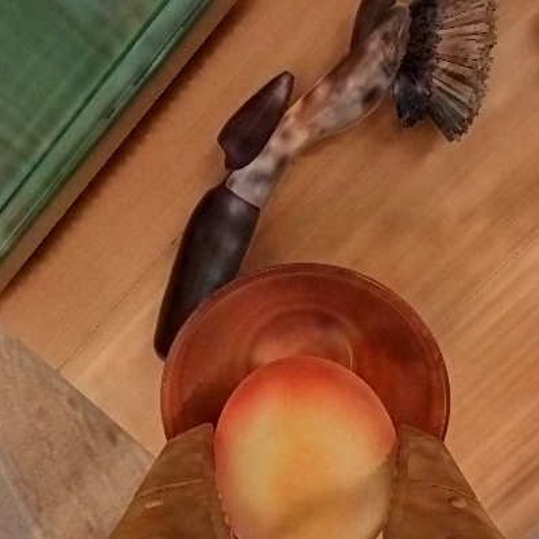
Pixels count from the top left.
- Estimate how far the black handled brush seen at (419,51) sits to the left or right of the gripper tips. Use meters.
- Right 0.054 m.
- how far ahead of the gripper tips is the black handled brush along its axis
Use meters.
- 0.057 m.
